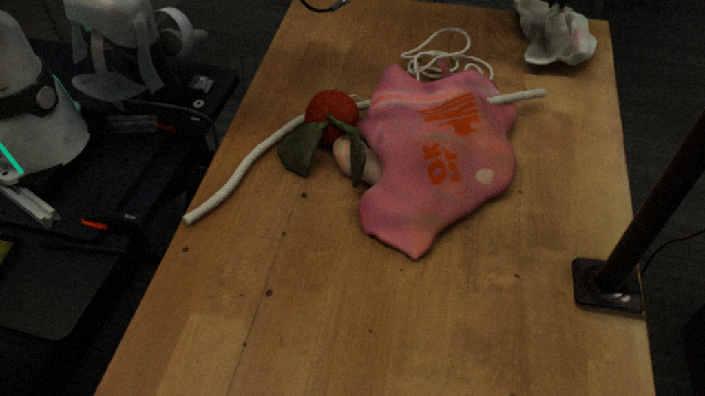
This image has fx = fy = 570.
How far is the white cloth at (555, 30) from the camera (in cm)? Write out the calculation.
True size ≈ 9.9 cm
Opposite edges: (555, 2), (555, 61)
Size in the image = 61 - 2 = 59 px
Distance = focal length · true size / size in the image = 570 · 9.9 / 59 = 95.6 cm
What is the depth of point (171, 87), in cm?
108.0
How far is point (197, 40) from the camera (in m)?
1.095
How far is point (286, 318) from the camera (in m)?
0.677
